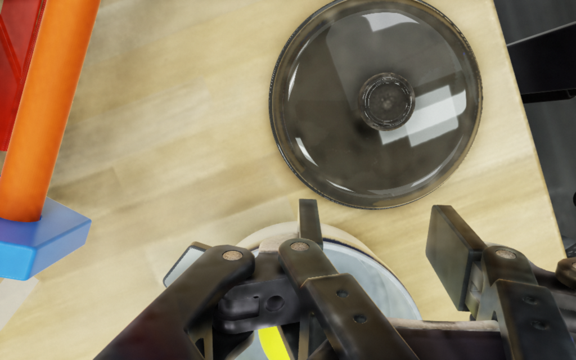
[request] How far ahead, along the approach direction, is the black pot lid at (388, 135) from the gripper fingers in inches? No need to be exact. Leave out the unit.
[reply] 3
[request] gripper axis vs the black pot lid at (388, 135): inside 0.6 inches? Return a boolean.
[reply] false
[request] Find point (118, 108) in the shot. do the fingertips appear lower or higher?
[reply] lower
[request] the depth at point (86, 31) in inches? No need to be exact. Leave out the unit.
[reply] 8
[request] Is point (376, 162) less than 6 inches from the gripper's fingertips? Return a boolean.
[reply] true
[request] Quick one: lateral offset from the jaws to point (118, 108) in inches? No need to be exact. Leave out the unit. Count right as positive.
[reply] -5
